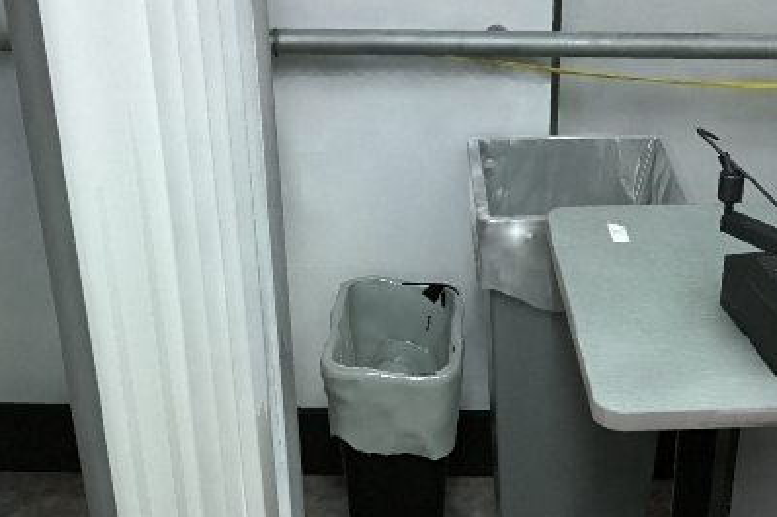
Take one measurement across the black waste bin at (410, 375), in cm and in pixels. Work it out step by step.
Actual size ≈ 21.6 cm
Edges: (330, 424), (456, 434)
Size in the image = sqrt((456 - 330)^2 + (434 - 424)^2) = 126 px
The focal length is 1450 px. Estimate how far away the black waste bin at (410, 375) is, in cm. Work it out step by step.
Distance from the camera = focal length * actual size / size in the image = 1450 * 21.6 / 126 = 248.6 cm
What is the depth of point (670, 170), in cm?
245.6
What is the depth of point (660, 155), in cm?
254.0
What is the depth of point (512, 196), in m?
2.605
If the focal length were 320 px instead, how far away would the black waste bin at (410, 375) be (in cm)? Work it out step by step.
Distance from the camera = focal length * actual size / size in the image = 320 * 21.6 / 126 = 54.9 cm
